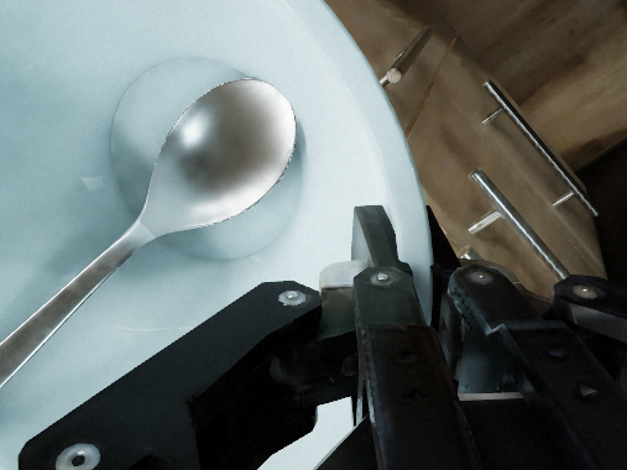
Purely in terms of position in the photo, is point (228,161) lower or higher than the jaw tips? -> higher
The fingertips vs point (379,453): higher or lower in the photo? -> higher
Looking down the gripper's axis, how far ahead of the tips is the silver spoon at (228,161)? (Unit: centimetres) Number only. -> 6.2
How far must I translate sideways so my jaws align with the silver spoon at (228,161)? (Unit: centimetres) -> 4.5 to the left
